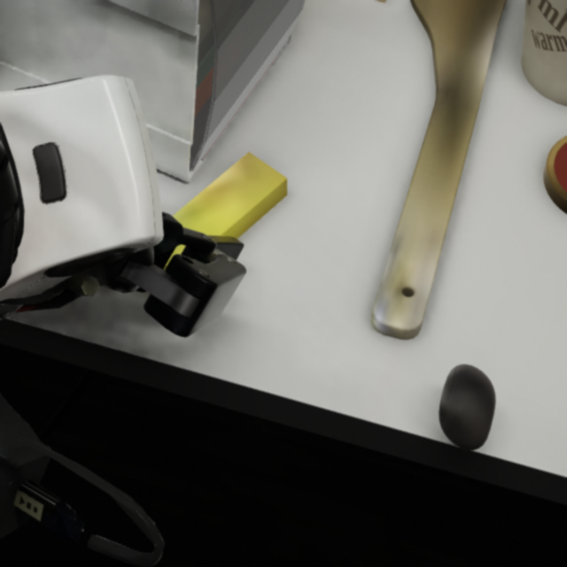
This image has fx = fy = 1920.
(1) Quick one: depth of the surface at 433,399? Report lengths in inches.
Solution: approx. 34.2 inches
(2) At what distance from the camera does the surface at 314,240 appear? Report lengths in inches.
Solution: approx. 36.2 inches
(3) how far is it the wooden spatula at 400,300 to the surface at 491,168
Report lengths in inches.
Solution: approx. 4.2 inches
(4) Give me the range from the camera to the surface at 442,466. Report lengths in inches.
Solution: approx. 34.4 inches
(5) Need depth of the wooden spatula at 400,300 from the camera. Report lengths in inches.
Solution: approx. 35.0 inches
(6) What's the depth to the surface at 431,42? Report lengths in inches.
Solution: approx. 39.5 inches
